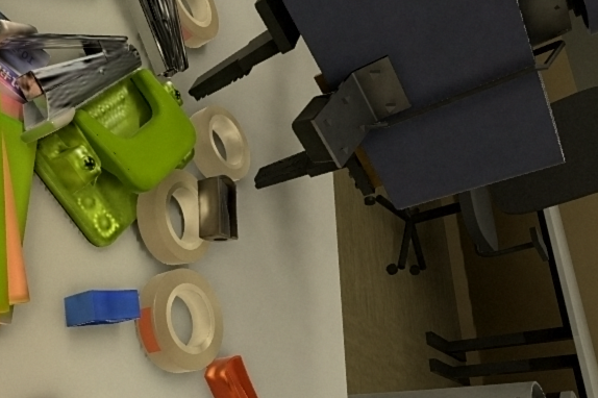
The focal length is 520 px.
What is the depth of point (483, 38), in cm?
21.4
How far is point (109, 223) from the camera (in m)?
0.23
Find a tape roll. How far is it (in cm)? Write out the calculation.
Pixel: (174, 352)
Edge pixels: (172, 270), (186, 371)
Apparent span = √((186 - 172)² + (371 - 270)²) = 102 px
Physical span ≈ 4.8 cm
Depth = focal length · physical span / apparent span = 520 · 4.8 / 102 = 24.5 cm
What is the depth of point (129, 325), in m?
0.24
